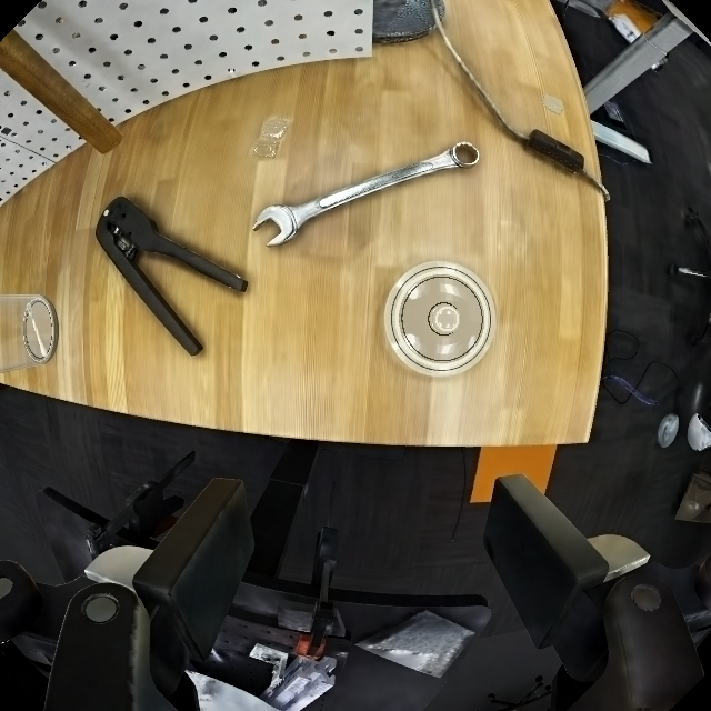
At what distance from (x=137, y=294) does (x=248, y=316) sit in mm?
122

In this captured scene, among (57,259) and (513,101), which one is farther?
(57,259)

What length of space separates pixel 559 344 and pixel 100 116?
451 mm

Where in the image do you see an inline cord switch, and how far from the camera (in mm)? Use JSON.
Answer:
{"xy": [554, 151], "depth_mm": 220}

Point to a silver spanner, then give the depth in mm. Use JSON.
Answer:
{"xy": [448, 159], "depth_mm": 236}

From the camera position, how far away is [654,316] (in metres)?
0.965

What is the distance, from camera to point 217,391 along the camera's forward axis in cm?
27.0

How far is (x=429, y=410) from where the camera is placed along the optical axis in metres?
0.268

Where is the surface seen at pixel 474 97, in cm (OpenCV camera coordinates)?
(11.6, -25.0, 23.2)

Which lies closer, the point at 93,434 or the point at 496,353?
the point at 496,353

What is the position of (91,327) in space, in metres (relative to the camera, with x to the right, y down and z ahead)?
(-0.279, -0.030, 0.266)

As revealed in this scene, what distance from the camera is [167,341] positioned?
26.5 cm

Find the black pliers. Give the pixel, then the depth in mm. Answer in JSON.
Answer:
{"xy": [113, 228], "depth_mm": 247}

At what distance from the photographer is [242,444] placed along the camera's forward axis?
1.053 m

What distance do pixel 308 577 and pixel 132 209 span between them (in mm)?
1370

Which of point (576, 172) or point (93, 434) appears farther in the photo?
point (93, 434)

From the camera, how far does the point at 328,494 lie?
106.8 centimetres

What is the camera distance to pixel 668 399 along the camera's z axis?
1005 mm

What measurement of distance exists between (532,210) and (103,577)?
1.102ft

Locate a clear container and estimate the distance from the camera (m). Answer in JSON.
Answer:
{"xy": [434, 306], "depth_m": 0.244}

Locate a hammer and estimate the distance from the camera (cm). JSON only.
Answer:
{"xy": [86, 120], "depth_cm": 14.8}

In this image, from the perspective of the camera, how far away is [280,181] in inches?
9.74
